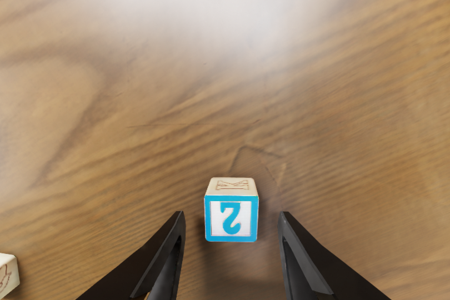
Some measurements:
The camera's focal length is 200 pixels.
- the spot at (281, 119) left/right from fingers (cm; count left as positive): -3.1
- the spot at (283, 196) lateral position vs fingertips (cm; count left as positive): -3.6
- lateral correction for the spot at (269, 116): right
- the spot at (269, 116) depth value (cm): 12.6
